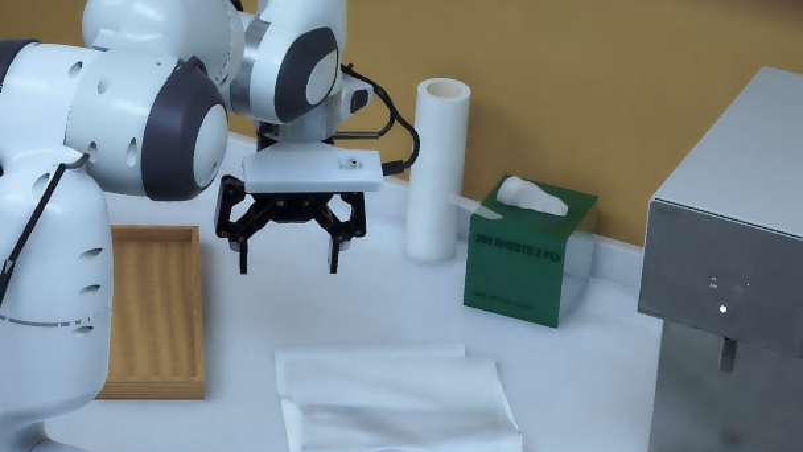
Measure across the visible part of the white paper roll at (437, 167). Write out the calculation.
True size ≈ 22.1 cm
Edge pixels: (429, 262), (445, 78)
Size in pixels = √((445 − 429)² + (262 − 78)²) = 185 px
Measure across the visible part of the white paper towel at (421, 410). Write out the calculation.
True size ≈ 24.5 cm
Edge pixels: (282, 410), (511, 410)
Size in pixels = 511 − 282 = 229 px
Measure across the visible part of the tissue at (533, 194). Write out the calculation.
True size ≈ 7.2 cm
Edge pixels: (500, 188), (562, 201)
Size in pixels = √((562 − 500)² + (201 − 188)²) = 63 px
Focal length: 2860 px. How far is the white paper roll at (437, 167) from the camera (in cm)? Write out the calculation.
Distance = focal length × true size ÷ size in pixels = 2860 × 22.1 ÷ 185 = 341.7 cm
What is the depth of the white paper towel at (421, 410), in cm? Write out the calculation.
Distance = focal length × true size ÷ size in pixels = 2860 × 24.5 ÷ 229 = 306.0 cm
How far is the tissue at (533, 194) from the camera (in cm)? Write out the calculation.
Distance = focal length × true size ÷ size in pixels = 2860 × 7.2 ÷ 63 = 326.9 cm
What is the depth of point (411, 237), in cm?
333.3
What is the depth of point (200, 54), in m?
2.364
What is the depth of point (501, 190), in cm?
322.9
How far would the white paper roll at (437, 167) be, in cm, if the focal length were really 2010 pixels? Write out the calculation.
Distance = focal length × true size ÷ size in pixels = 2010 × 22.1 ÷ 185 = 240.1 cm
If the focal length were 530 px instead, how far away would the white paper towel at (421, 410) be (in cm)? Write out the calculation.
Distance = focal length × true size ÷ size in pixels = 530 × 24.5 ÷ 229 = 56.7 cm
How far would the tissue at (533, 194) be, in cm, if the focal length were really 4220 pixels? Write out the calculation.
Distance = focal length × true size ÷ size in pixels = 4220 × 7.2 ÷ 63 = 482.3 cm
